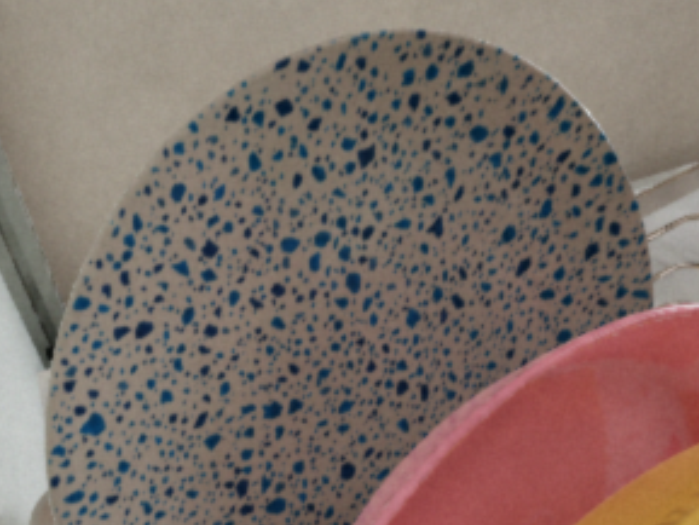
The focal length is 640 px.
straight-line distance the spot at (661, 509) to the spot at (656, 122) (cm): 57.7
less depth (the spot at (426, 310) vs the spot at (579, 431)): spot at (579, 431)
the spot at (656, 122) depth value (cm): 64.7
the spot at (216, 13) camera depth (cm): 40.8
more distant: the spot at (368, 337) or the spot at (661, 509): spot at (368, 337)
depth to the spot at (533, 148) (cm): 25.1
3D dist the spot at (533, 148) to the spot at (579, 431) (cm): 10.1
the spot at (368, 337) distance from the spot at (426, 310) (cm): 2.5
